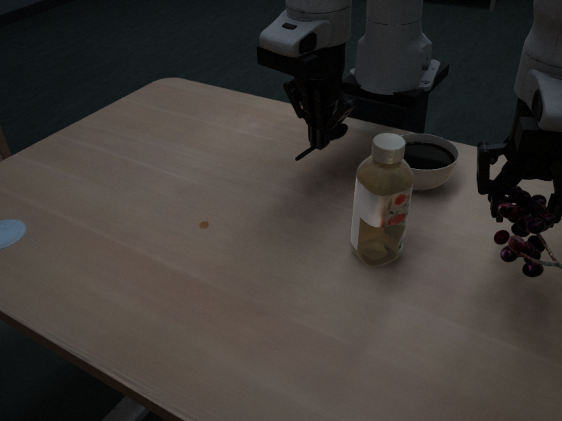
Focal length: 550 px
What's the depth of point (x=170, y=134) in this frame? Answer in a sentence.
Point (x=170, y=134) appears at a camera distance of 42.3 inches.
What's the depth of point (x=460, y=351) in this frame? Answer in a sentence.
Point (x=460, y=351) appears at a camera distance of 24.5 inches.
What's the depth of point (x=411, y=110) in this frame? Answer in a sentence.
Point (x=411, y=110) appears at a camera distance of 45.7 inches.
What's the depth of point (x=396, y=382) in this frame? Answer in a sentence.
Point (x=396, y=382) appears at a camera distance of 23.3 inches.
What's the depth of point (x=22, y=289) in this frame? Answer in a sentence.
Point (x=22, y=289) appears at a camera distance of 29.0 inches.
What's the depth of point (x=71, y=330) in this frame? Answer in a sentence.
Point (x=71, y=330) appears at a camera distance of 26.5 inches.
How far away from the viewer does point (x=211, y=210) sit? Answer in a sentence.
The depth of point (x=211, y=210) is 34.0 inches.
